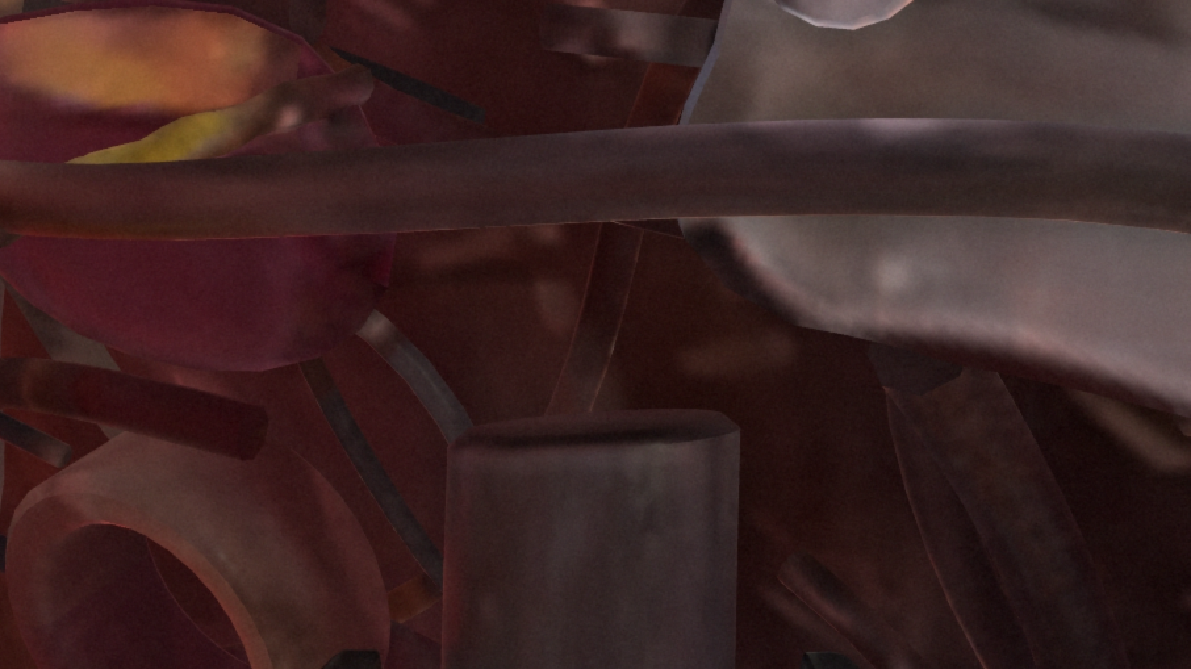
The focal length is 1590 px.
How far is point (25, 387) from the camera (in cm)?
13.8
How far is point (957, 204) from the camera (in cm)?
6.8
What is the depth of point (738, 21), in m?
0.088
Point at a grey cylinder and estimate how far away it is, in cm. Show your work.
Pixel: (592, 643)
Edge pixels: (441, 622), (736, 628)
Span in pixels = √((736 - 441)² + (628 - 622)²) = 295 px
True span ≈ 2.0 cm
Depth = focal length · true span / span in pixels = 1590 · 2.0 / 295 = 10.8 cm
